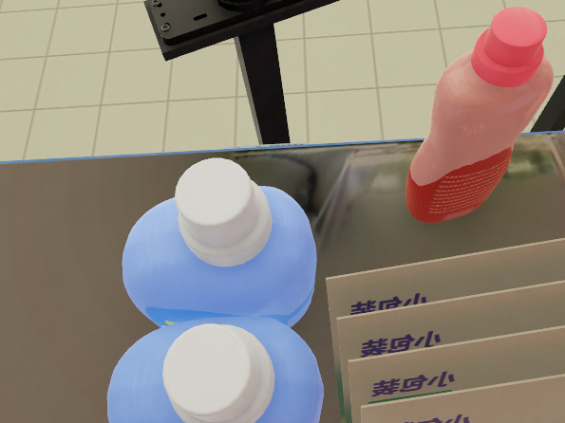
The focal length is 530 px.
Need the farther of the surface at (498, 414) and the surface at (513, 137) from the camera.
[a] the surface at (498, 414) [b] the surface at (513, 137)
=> [b]
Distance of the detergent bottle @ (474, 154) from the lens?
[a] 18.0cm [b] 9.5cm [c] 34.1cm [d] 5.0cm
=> [c]
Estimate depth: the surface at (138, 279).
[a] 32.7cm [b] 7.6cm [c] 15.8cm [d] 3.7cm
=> [a]
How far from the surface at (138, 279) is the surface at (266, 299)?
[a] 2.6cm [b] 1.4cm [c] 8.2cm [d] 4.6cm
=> [c]
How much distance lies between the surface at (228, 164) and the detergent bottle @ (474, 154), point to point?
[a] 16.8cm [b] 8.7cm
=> [a]
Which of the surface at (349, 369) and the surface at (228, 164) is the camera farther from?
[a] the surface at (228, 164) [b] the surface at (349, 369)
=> [a]
